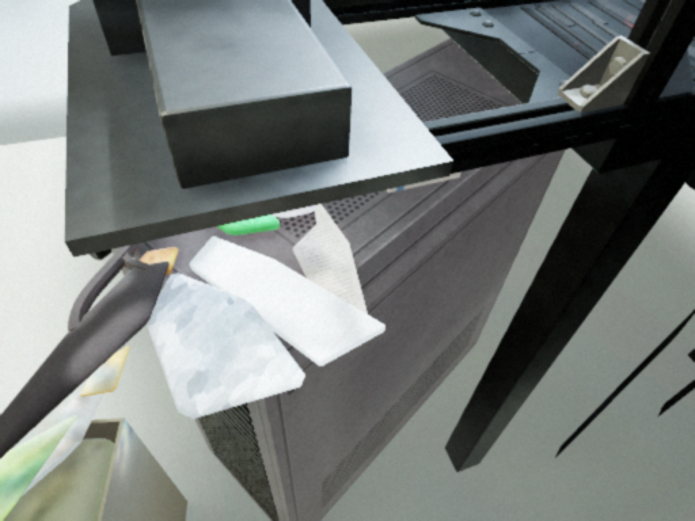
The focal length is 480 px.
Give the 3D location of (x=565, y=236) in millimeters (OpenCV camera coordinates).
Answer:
(210, -23, 460)

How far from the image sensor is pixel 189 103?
0.162 metres

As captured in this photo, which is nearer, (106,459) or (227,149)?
(227,149)

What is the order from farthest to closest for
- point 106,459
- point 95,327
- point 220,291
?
point 106,459, point 220,291, point 95,327

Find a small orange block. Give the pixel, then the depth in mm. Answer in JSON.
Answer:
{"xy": [156, 258], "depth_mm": 375}

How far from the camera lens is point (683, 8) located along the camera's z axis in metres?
0.212

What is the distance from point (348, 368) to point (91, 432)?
0.343m

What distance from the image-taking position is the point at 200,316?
33.2 centimetres

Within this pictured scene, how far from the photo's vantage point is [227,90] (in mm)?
169

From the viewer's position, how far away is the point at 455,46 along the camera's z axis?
26.08 inches

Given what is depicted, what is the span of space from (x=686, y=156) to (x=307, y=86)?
1.059ft

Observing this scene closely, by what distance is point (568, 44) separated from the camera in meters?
0.341

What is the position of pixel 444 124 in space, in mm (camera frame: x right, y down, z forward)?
(47, -66, 232)

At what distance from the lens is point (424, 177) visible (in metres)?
0.200

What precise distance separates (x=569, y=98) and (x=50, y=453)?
0.569m

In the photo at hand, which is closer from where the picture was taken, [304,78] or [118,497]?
[304,78]

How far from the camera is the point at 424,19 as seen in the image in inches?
13.88

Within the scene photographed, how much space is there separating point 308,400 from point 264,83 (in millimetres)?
318
